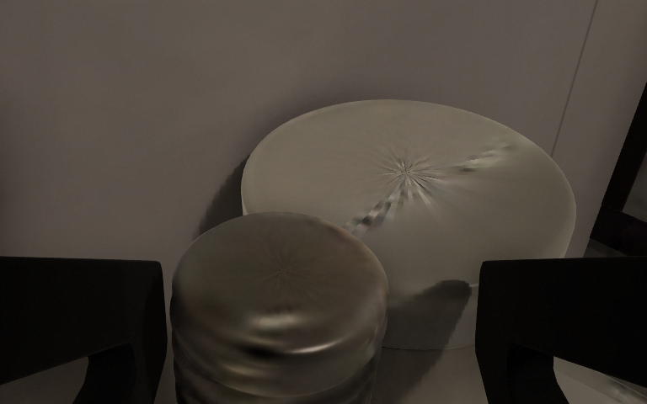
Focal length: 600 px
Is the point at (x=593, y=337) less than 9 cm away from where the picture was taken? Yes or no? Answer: yes
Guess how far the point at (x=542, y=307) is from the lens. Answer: approximately 6.3 cm
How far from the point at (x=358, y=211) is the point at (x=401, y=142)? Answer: approximately 2.6 cm
